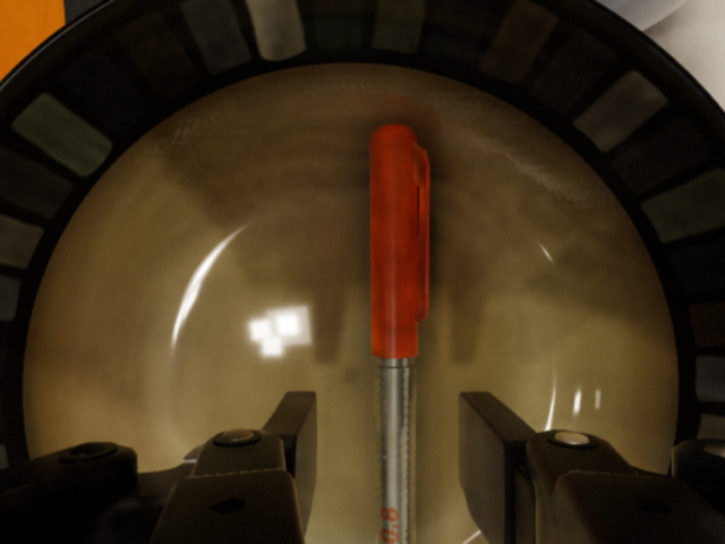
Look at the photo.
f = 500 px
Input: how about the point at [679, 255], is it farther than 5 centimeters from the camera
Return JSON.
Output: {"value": true}
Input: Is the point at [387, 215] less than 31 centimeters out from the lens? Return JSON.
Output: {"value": true}
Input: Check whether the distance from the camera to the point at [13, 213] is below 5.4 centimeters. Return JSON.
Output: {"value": false}
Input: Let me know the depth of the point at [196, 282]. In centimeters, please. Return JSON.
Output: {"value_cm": 14.7}
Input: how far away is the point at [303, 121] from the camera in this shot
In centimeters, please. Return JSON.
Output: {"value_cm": 13.8}
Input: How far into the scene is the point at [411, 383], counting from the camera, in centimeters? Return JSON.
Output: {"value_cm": 13.2}
